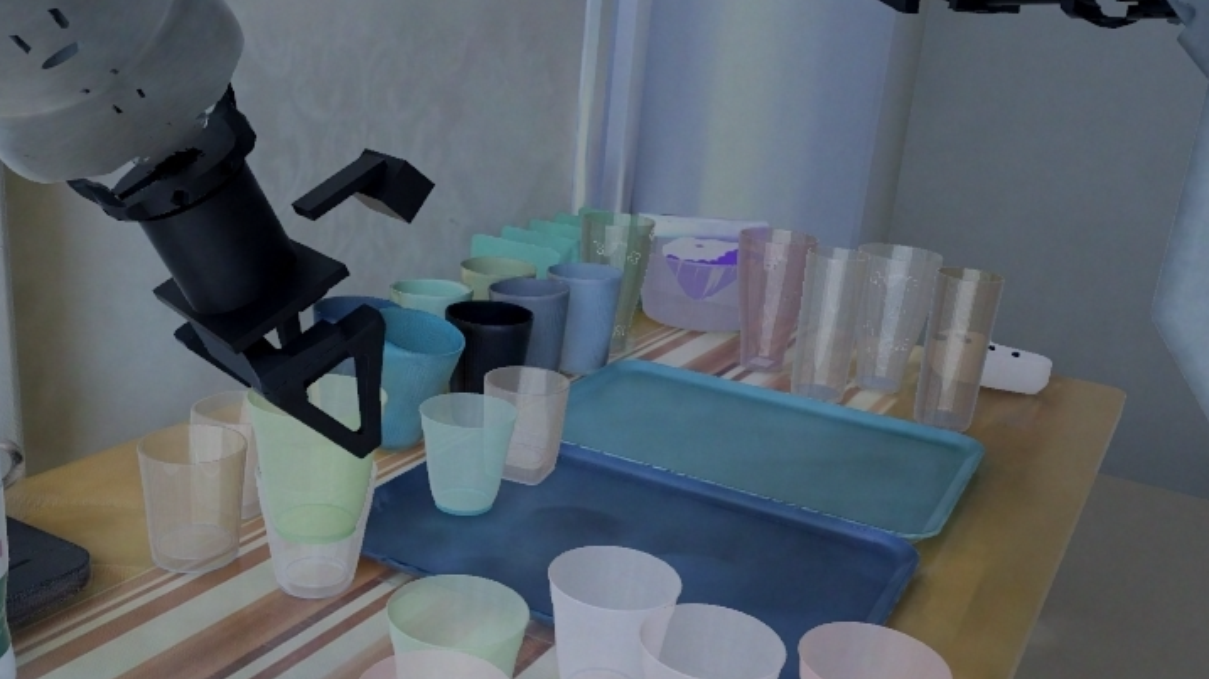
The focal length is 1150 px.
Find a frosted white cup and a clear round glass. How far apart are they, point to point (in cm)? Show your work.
Frosted white cup: pixel (594, 678), depth ≈ 62.5 cm
Clear round glass: pixel (209, 496), depth ≈ 74.2 cm
Offset in the image plane ≈ 25.4 cm
Depth offset = 74.2 - 62.5 = 11.7 cm
Straight-line distance = √(offset in the image plane² + depth offset²) = √(25.4² + 11.7²) = 28.0 cm
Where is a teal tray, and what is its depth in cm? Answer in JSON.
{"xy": [884, 477], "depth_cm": 98.8}
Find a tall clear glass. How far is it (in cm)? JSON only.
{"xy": [816, 359], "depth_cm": 114.9}
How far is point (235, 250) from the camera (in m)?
0.53
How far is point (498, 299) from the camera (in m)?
1.09
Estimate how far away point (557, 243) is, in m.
1.37
